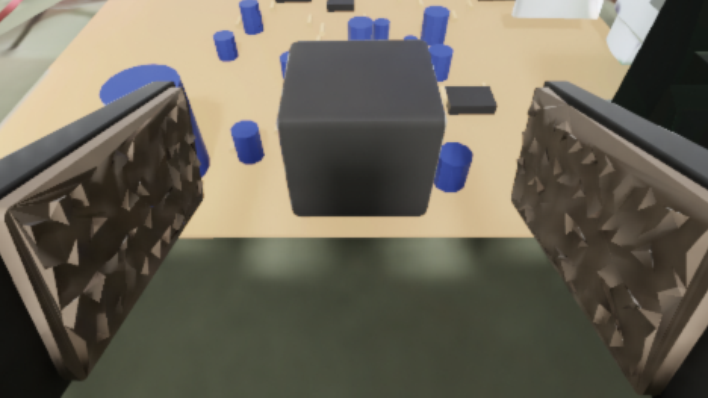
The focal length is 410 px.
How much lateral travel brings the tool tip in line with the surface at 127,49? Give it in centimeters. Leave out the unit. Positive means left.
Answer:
12
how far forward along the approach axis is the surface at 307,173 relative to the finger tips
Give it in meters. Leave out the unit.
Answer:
0.03
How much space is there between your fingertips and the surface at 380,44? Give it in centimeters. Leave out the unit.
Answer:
6
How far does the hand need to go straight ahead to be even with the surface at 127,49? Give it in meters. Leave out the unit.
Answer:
0.14
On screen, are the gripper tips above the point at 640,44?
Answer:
no
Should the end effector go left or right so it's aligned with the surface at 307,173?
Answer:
left
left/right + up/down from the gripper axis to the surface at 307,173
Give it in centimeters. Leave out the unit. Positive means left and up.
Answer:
[1, -2]
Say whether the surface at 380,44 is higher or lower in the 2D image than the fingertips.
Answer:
higher
